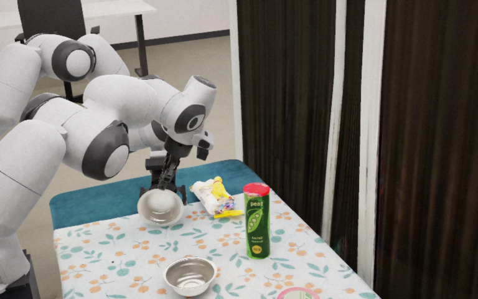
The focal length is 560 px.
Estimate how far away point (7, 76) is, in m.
1.324
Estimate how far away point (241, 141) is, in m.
2.499
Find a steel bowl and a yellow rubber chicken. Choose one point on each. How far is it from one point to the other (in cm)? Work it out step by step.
Steel bowl: pixel (164, 204), depth ≈ 168.4 cm
Yellow rubber chicken: pixel (219, 187), depth ≈ 173.2 cm
Offset across the image ≈ 17.1 cm
Depth offset = 173.2 - 168.4 = 4.8 cm
Total distance = sqrt(offset across the image^2 + depth offset^2) = sqrt(17.1^2 + 4.8^2) = 17.8 cm
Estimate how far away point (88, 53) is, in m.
1.399
